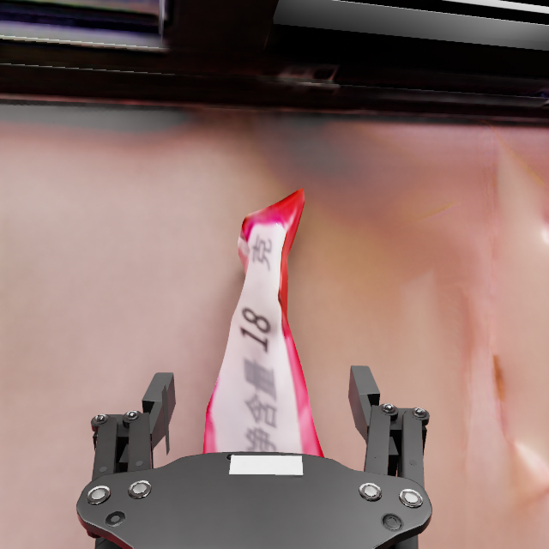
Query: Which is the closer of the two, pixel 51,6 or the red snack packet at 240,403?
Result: The red snack packet at 240,403
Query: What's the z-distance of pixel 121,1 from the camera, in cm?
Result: About 25.7 centimetres
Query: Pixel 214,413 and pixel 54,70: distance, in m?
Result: About 0.196 metres
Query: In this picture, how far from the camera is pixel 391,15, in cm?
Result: About 28.8 centimetres
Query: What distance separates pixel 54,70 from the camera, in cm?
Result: About 25.2 centimetres
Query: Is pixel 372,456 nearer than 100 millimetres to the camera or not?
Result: Nope
